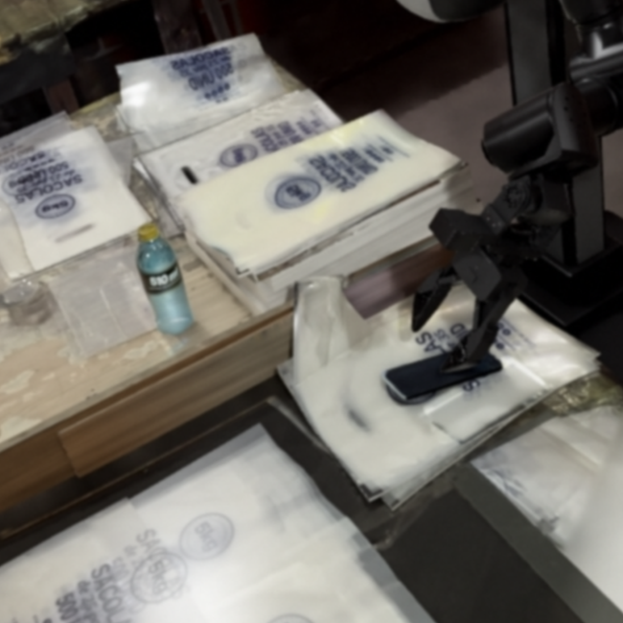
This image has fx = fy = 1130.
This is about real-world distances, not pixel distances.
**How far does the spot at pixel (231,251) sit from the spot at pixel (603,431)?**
~0.59 m

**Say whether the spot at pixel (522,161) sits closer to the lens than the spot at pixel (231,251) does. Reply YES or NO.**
YES

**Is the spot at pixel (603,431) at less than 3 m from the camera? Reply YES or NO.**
YES

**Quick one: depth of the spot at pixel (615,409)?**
~1.44 m

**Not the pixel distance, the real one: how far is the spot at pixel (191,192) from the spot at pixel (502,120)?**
~0.60 m

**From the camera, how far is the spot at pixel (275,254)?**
~1.61 m

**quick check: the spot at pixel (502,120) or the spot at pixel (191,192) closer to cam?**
The spot at pixel (502,120)

